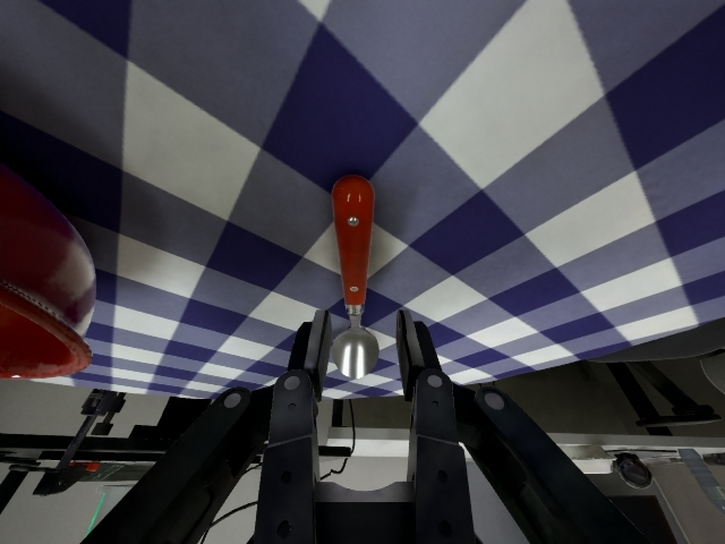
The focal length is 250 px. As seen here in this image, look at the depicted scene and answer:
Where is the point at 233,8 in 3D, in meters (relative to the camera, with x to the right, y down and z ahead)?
(-0.034, -0.070, 0.066)

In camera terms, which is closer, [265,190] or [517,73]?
[517,73]

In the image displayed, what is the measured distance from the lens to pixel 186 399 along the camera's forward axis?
491mm

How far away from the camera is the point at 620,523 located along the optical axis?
5.6cm

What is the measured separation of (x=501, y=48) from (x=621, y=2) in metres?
0.03

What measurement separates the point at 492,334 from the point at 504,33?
205mm

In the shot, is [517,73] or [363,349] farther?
[363,349]

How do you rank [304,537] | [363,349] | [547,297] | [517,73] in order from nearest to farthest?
1. [304,537]
2. [517,73]
3. [547,297]
4. [363,349]

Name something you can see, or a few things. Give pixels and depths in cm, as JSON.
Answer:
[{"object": "spoon", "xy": [365, 350], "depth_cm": 22.3}]

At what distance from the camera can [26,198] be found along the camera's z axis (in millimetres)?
88

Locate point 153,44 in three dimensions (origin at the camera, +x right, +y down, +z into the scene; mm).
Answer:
(-60, -65, 71)

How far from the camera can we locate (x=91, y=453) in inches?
14.71

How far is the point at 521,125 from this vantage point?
87 mm

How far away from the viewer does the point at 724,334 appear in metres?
0.78

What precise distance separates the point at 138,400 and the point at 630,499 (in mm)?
2573

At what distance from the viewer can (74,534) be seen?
3.453 feet

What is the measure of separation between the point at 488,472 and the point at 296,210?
124 millimetres

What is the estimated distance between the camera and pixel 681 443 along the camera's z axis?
850 millimetres
